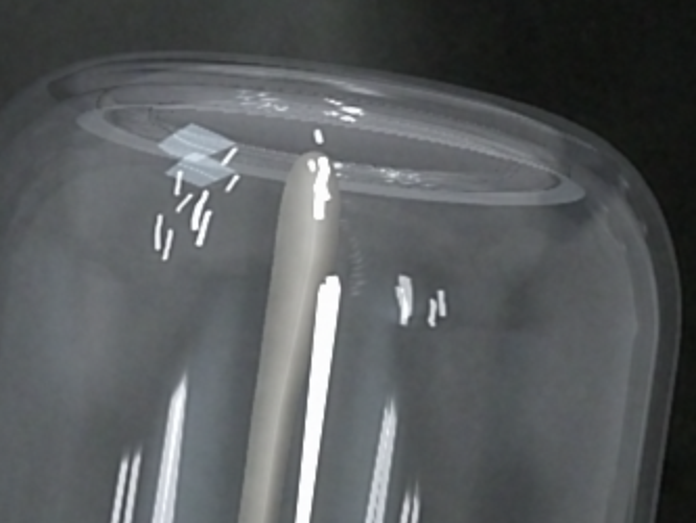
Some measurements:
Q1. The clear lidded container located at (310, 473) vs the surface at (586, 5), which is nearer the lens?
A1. Going with the clear lidded container located at (310, 473).

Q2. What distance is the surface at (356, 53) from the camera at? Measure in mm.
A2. Depth: 240 millimeters.

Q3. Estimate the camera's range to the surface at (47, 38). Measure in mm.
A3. Maybe 221 millimeters.

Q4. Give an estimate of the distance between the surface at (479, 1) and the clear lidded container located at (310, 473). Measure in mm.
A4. ~114 millimeters

